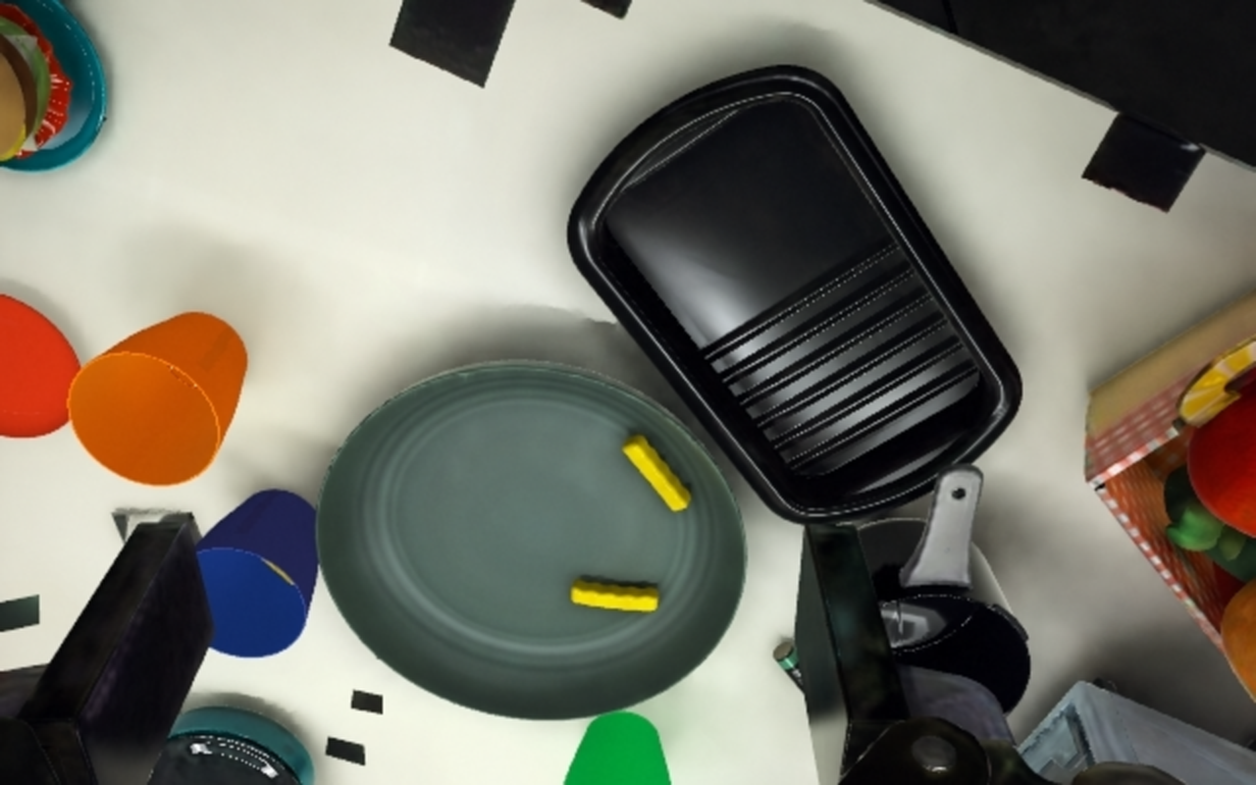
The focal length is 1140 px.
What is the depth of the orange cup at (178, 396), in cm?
58.2
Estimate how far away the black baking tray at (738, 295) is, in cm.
57.9
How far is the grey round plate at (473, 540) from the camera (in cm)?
66.7
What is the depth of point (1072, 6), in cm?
125.3
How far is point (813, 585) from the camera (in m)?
0.15
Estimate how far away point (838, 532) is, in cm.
15.4
